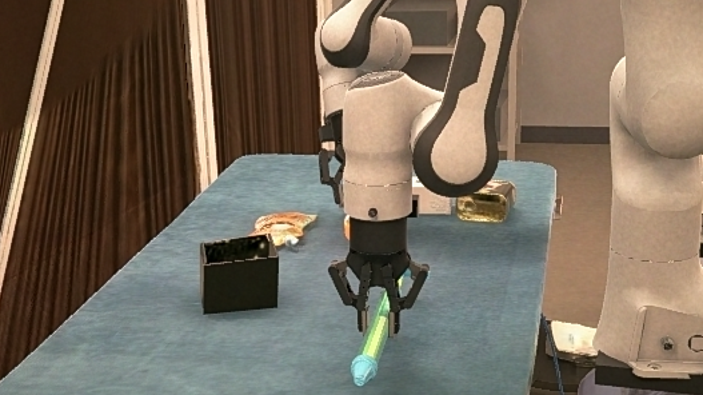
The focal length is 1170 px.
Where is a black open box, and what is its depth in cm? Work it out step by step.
Location: (240, 279)
Endpoints: (200, 277), (278, 270)
Span in pixels = √((278 - 200)² + (277 - 270)²) = 78 px
Real span ≈ 11.9 cm
Depth = focal length · real span / span in pixels = 1170 · 11.9 / 78 = 178.5 cm
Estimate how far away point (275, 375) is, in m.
1.563
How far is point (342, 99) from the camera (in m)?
2.028
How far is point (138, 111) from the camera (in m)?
2.573
